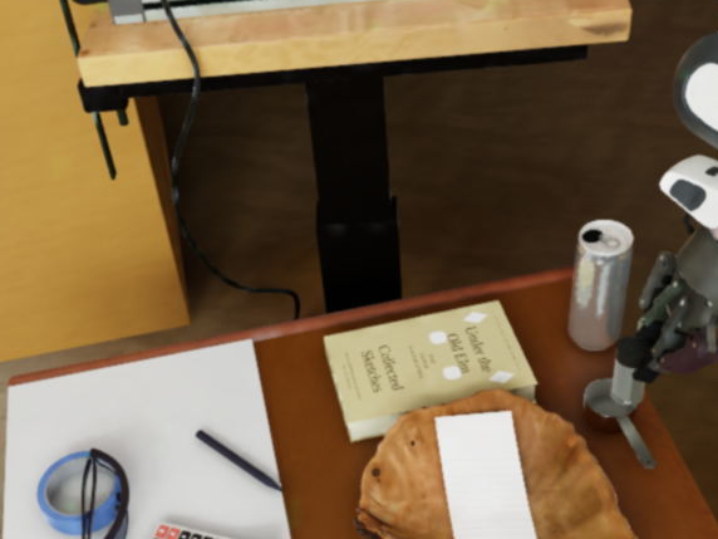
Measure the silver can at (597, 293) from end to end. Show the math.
True span ≈ 15.1 cm
Edges: (589, 350), (608, 220)
Span in pixels = √((608 - 589)² + (350 - 220)²) = 131 px
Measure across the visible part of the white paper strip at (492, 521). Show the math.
True span ≈ 7.8 cm
Edges: (453, 530), (530, 514)
Span in pixels = √((530 - 453)² + (530 - 514)²) = 79 px
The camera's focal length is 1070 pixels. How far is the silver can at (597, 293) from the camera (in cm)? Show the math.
Depth = focal length × true span / span in pixels = 1070 × 15.1 / 131 = 123.3 cm
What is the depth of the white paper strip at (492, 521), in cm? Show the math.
Depth = focal length × true span / span in pixels = 1070 × 7.8 / 79 = 105.6 cm
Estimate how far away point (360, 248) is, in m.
1.453
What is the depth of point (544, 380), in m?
1.182
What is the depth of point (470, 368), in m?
1.165
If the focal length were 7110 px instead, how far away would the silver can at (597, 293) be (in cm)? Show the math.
Depth = focal length × true span / span in pixels = 7110 × 15.1 / 131 = 819.5 cm
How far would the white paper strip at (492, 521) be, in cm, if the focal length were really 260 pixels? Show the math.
Depth = focal length × true span / span in pixels = 260 × 7.8 / 79 = 25.7 cm
